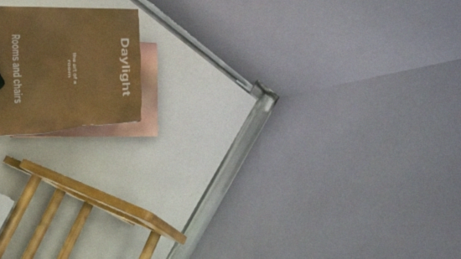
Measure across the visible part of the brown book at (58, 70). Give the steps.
True size ≈ 15.1 cm
Opposite edges: (56, 7), (61, 129)
Size in the image = √((61 − 56)² + (129 − 7)²) = 122 px
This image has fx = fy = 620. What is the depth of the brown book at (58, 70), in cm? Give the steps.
Distance = focal length × true size ÷ size in the image = 620 × 15.1 ÷ 122 = 76.7 cm
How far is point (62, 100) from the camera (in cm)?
76.8
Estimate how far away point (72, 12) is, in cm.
77.8
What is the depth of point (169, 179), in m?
1.00
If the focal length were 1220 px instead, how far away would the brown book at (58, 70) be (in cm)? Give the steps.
Distance = focal length × true size ÷ size in the image = 1220 × 15.1 ÷ 122 = 151.0 cm
